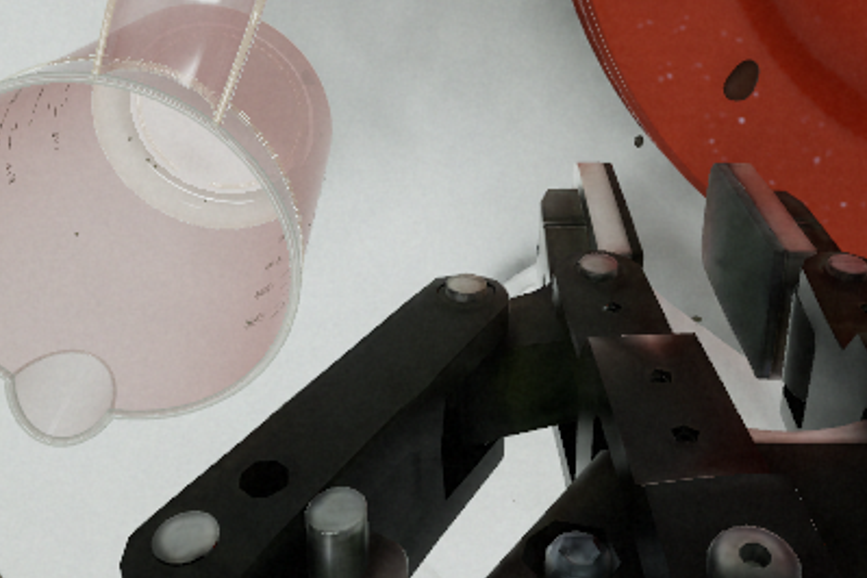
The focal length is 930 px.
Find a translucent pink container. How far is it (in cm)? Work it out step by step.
Location: (170, 77)
Edge pixels: (70, 52), (302, 283)
Size in pixels = sqrt((302 - 70)^2 + (283 - 52)^2) = 327 px
True size ≈ 6.6 cm
Distance from the camera = focal length * true size / size in pixels = 930 * 6.6 / 327 = 18.8 cm
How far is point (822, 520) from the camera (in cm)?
8.6
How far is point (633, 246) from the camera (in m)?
0.135
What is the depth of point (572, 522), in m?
0.085
